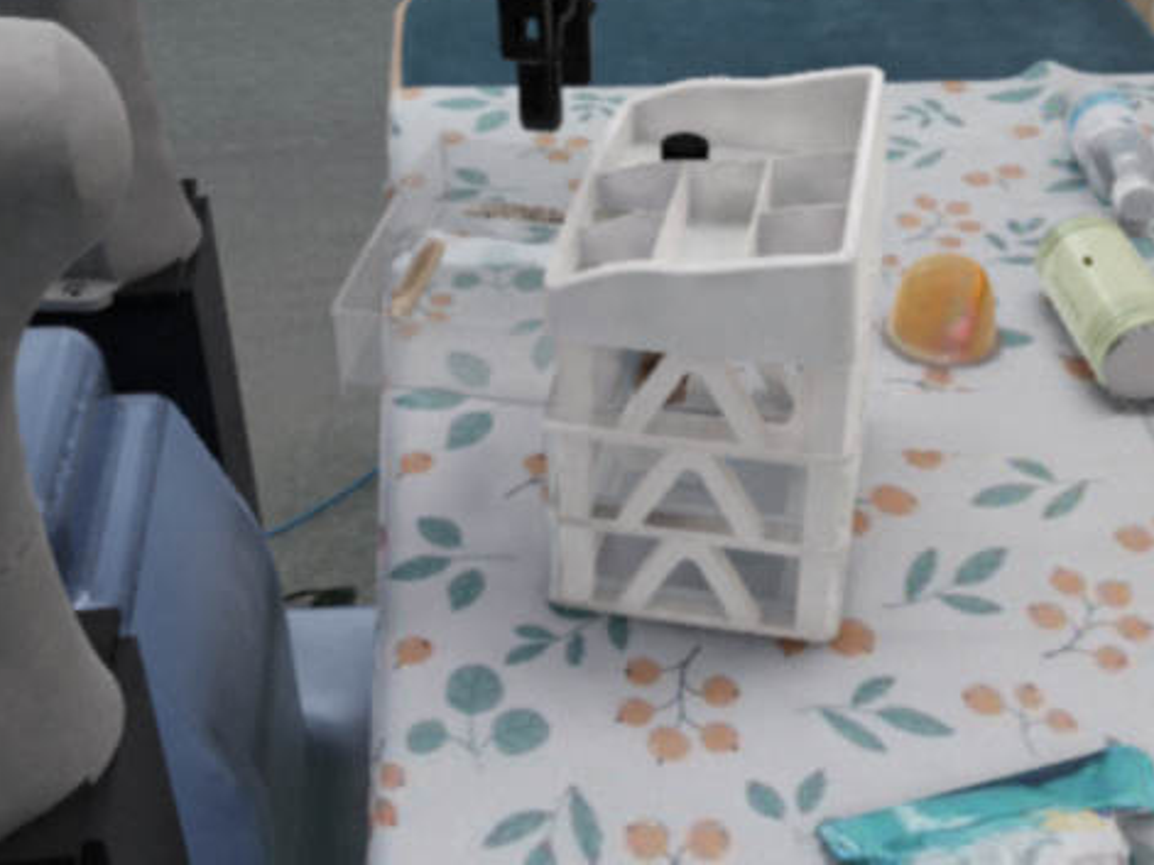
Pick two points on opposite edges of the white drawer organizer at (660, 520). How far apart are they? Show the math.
True size ≈ 28.6 cm
Edge pixels: (333, 301), (869, 356)
Apparent size = √((869 − 333)² + (356 − 301)²) = 539 px
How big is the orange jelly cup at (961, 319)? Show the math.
True size ≈ 8.5 cm
Edge pixels: (896, 287), (1003, 340)
Apparent size = √((1003 − 896)² + (340 − 287)²) = 119 px
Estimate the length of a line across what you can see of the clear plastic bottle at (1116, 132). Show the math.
True size ≈ 5.3 cm
Edge pixels: (1075, 153), (1139, 121)
Apparent size = √((1139 − 1075)² + (153 − 121)²) = 72 px
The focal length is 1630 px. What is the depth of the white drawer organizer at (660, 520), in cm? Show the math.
Depth = focal length × true size / apparent size = 1630 × 28.6 / 539 = 86.5 cm
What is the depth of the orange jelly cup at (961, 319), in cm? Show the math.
Depth = focal length × true size / apparent size = 1630 × 8.5 / 119 = 116.4 cm
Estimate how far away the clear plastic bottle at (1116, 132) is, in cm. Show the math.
Depth = focal length × true size / apparent size = 1630 × 5.3 / 72 = 120.0 cm
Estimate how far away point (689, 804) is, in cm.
80.4
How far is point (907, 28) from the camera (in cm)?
157.3
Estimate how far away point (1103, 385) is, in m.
1.087
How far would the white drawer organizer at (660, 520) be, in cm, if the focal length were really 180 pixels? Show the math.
Depth = focal length × true size / apparent size = 180 × 28.6 / 539 = 9.6 cm
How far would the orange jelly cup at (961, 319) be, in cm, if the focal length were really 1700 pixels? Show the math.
Depth = focal length × true size / apparent size = 1700 × 8.5 / 119 = 121.4 cm
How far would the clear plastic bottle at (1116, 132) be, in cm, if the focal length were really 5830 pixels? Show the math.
Depth = focal length × true size / apparent size = 5830 × 5.3 / 72 = 429.2 cm
